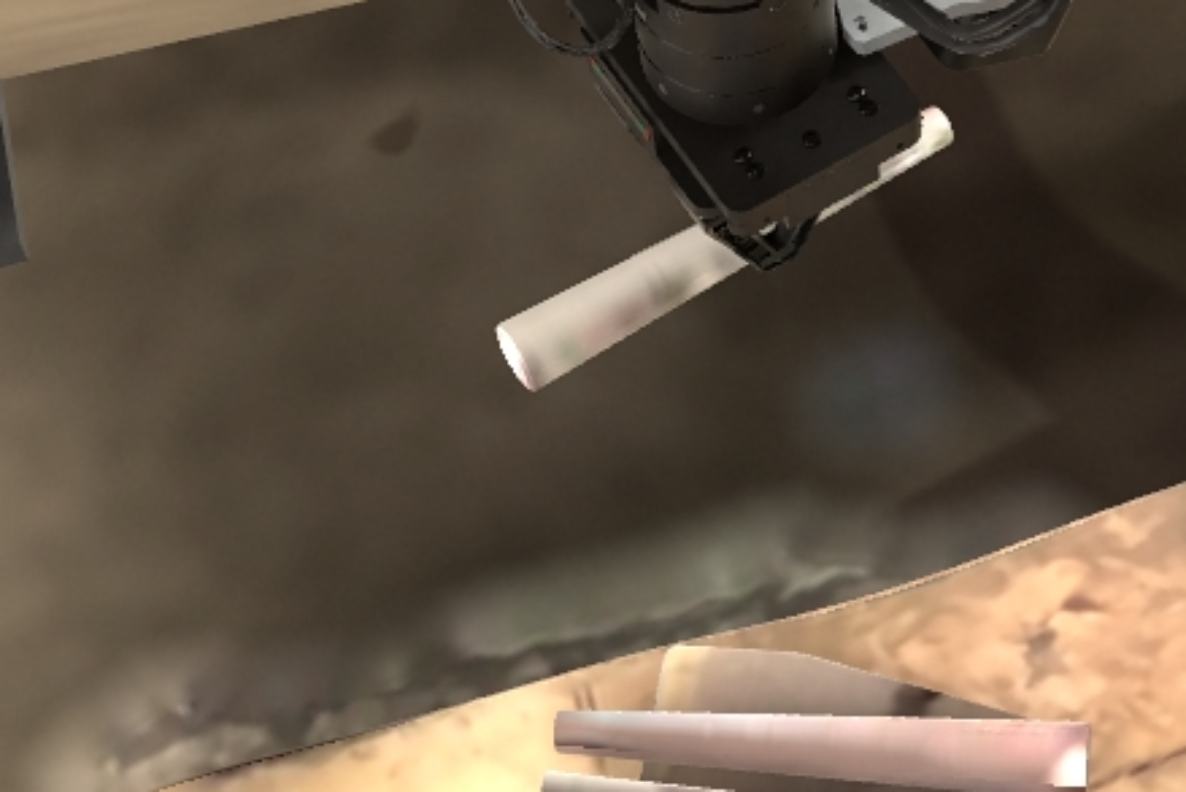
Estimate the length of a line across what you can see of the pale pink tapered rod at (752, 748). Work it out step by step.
True size ≈ 16.0 cm
Edge pixels: (554, 740), (1088, 762)
Apparent size = √((1088 - 554)² + (762 - 740)²) = 534 px
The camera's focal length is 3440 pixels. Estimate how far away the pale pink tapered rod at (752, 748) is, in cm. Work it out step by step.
Distance = focal length · true size / apparent size = 3440 · 16.0 / 534 = 103.1 cm
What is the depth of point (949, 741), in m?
1.014
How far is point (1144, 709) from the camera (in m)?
1.052
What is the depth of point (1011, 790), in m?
1.013
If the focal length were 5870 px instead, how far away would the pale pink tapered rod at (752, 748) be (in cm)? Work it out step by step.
Distance = focal length · true size / apparent size = 5870 · 16.0 / 534 = 175.9 cm
